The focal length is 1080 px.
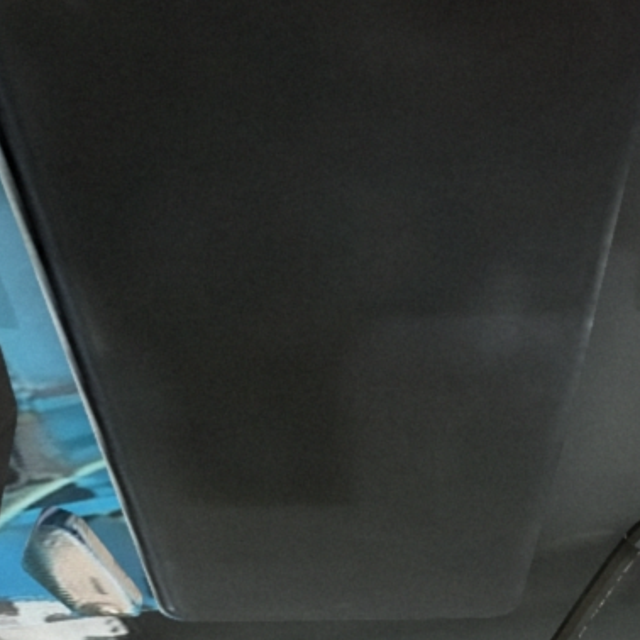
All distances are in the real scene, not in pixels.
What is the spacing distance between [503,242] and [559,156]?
16 millimetres

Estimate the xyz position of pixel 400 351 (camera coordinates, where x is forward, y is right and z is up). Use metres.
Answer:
(0.158, 0.012, -0.005)

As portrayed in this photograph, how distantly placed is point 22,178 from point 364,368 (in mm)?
57

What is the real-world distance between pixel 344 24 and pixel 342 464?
0.090 metres

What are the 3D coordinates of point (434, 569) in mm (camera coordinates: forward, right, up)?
(216, 23, -50)

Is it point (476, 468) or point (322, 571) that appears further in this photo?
point (322, 571)

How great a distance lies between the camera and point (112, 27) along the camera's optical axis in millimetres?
114

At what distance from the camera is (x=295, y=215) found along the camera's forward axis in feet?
0.446

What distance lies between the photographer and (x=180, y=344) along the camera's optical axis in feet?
0.516

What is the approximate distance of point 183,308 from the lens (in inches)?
5.94

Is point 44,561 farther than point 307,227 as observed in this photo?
Yes

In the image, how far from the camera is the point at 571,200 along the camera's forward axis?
133mm

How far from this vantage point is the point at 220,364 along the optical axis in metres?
0.161

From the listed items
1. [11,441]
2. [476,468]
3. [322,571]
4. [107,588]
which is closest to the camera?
[11,441]

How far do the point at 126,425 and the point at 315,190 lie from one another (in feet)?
0.201

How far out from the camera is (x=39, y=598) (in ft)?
0.830

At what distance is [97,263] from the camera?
5.65 inches
